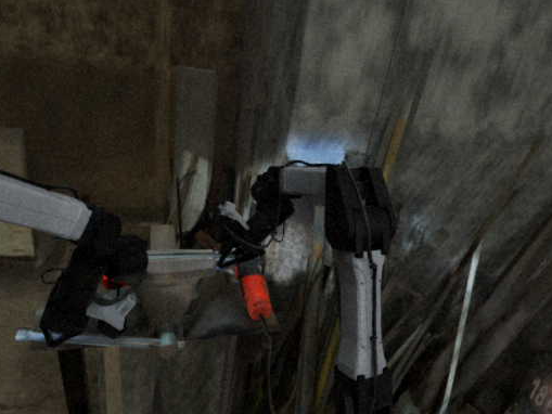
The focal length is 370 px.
Input: Quick one: the surface at (x=387, y=387) or the surface at (x=188, y=281), which is farther out from the camera?
Output: The surface at (x=188, y=281), I'd say.
Input: Depth to the surface at (x=524, y=259), please. Round it.
Output: 51 inches.
Input: Which of the surface at (x=0, y=214) and the surface at (x=352, y=262) is the camera farther from?
Output: Probably the surface at (x=352, y=262).
Input: Please report the distance between the lens and the surface at (x=457, y=409). Round it.
Output: 56 inches or so.
Input: what depth is the surface at (x=329, y=168) at
Round it.
Output: About 22 inches.
